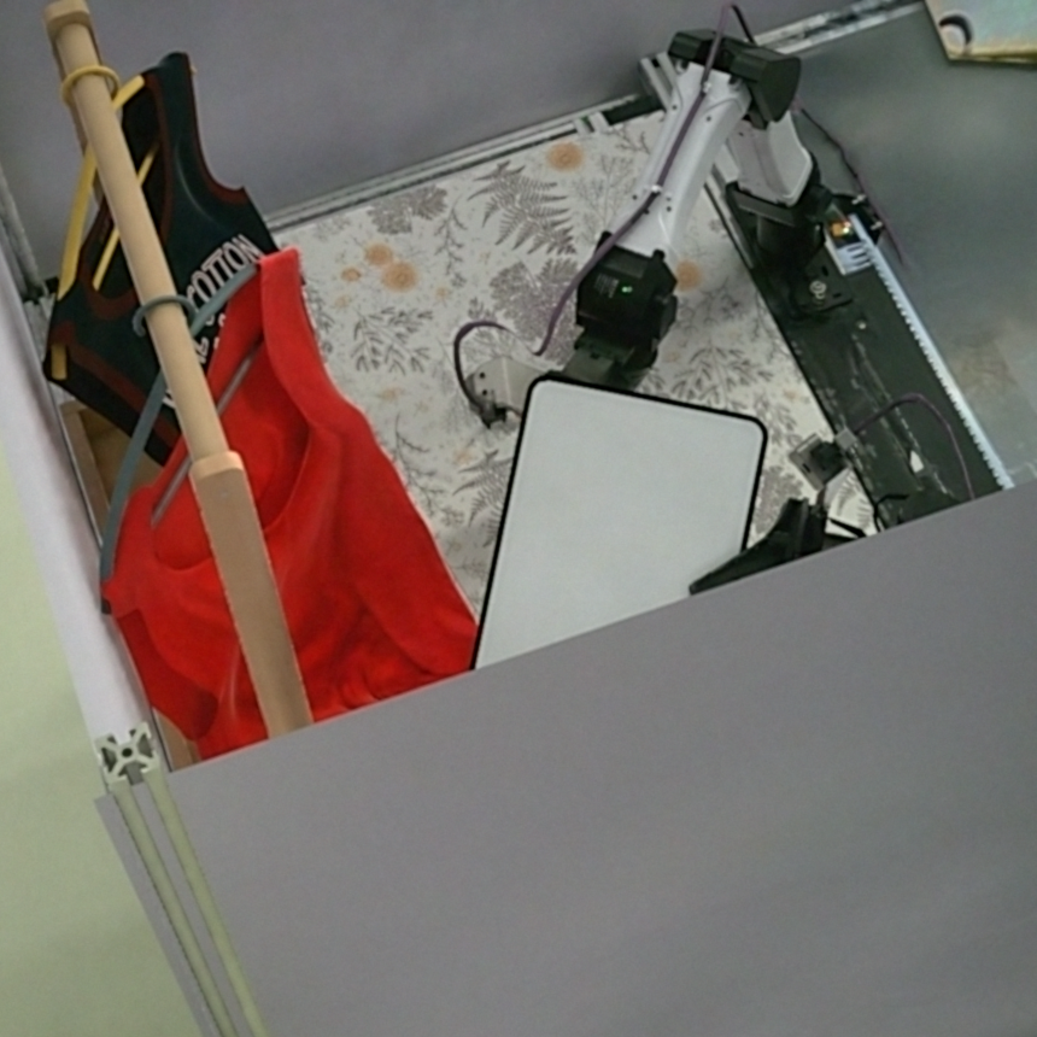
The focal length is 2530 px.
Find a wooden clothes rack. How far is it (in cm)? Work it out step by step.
Position in the image: (227, 523)
Edges: (205, 524), (255, 509)
Apparent span = √((255 − 205)² + (524 − 509)²) = 52 px
Real span ≈ 4.0 cm
Distance from the camera = focal length × real span / apparent span = 2530 × 4.0 / 52 = 194.6 cm
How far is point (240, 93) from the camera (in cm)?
270.8
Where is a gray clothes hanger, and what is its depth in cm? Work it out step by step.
Position in the image: (153, 396)
Edges: (100, 603), (156, 377)
Apparent span = √((156 − 100)² + (603 − 377)²) = 233 px
Real span ≈ 19.0 cm
Distance from the camera = focal length × real span / apparent span = 2530 × 19.0 / 233 = 206.3 cm
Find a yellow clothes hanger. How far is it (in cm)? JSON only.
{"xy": [78, 218], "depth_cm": 217.8}
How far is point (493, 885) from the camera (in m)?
1.59
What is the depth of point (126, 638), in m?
2.15
